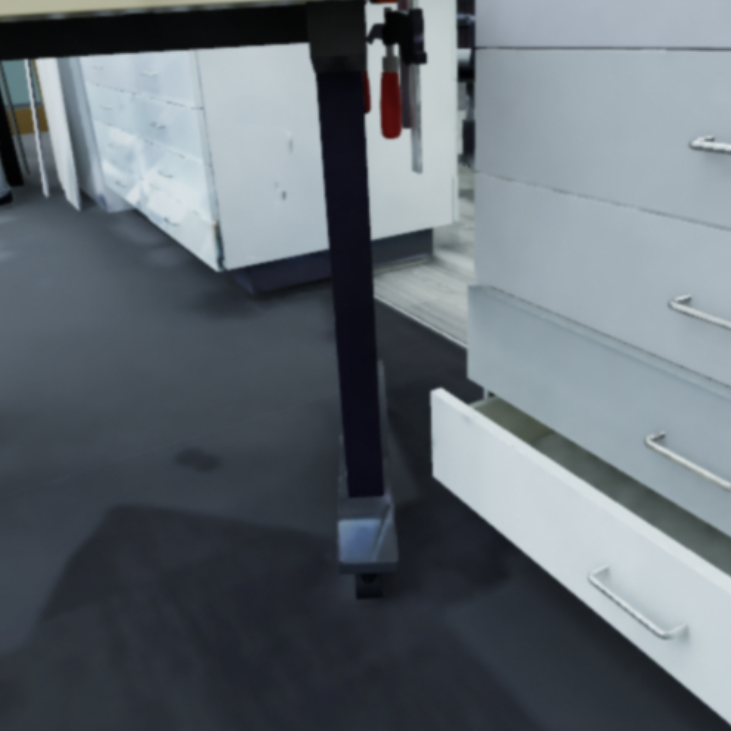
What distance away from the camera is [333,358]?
5.750ft

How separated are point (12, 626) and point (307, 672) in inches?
16.85

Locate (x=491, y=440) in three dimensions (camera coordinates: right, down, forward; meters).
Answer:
(0.156, 0.094, 0.911)

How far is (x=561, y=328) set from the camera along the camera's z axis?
0.84m

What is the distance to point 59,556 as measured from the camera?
1.14 meters

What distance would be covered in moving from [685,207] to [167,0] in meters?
0.50

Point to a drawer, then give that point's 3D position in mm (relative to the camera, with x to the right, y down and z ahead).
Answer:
(656,108), at (264, -233, 667)

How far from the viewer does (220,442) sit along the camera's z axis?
142.8 cm

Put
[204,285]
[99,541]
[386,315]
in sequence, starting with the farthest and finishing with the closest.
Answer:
[204,285] > [386,315] > [99,541]

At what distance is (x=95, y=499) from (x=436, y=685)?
2.292 ft

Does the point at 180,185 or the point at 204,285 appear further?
the point at 204,285

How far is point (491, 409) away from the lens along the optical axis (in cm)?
103.0

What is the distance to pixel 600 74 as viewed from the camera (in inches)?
28.07

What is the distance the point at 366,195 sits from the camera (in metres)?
0.89

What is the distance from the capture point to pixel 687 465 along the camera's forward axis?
0.69m

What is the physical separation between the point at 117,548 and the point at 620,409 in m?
0.79

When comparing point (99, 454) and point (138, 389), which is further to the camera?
point (138, 389)

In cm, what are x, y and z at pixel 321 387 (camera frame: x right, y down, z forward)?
(-9.8, 4.9, 161.5)
